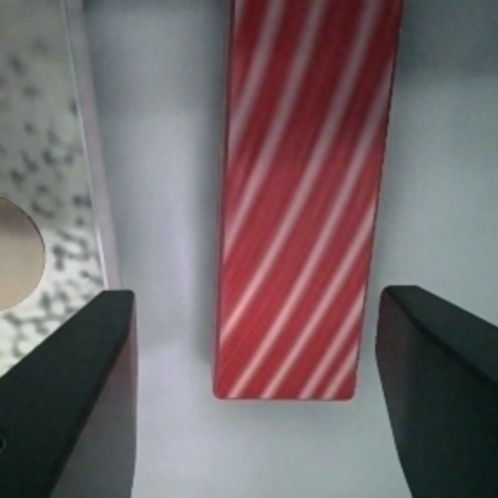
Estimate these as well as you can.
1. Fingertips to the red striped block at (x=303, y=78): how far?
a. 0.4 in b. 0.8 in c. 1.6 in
c
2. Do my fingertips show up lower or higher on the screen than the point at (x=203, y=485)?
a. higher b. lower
a
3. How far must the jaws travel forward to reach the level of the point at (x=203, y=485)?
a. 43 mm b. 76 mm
a
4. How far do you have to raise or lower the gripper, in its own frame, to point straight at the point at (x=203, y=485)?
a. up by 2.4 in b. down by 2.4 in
b
